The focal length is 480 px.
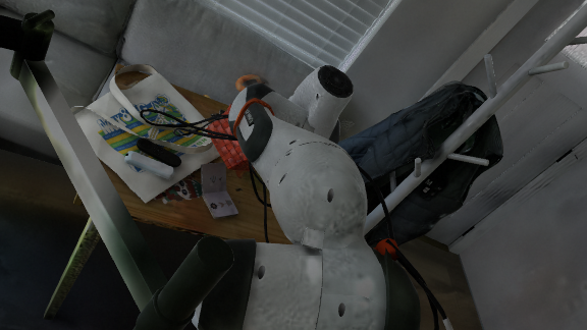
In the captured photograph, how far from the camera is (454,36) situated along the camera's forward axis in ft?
7.70

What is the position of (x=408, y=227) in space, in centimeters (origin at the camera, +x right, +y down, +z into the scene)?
(35.7, 19.5, 150.6)

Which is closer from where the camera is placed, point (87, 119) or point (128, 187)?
point (128, 187)

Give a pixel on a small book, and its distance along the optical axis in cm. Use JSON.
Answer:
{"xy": [216, 181], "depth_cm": 117.7}

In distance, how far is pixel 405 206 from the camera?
4.841ft

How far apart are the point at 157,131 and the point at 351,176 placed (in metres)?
0.82

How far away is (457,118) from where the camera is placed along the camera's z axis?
1.29 m

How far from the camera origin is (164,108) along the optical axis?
128.4 centimetres

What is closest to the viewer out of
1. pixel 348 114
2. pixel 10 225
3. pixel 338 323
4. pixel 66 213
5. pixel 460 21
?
pixel 338 323

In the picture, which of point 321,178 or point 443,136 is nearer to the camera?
point 321,178

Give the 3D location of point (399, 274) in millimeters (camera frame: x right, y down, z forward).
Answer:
(103, 106, 467)

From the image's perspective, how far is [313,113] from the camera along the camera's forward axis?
2.587ft

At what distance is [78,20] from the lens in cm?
204.1

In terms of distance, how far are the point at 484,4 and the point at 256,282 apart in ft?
7.24

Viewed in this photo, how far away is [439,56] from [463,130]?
125.9 centimetres

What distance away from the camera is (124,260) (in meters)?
0.39

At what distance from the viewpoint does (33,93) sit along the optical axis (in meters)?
0.46

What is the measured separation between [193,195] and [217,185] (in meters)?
0.07
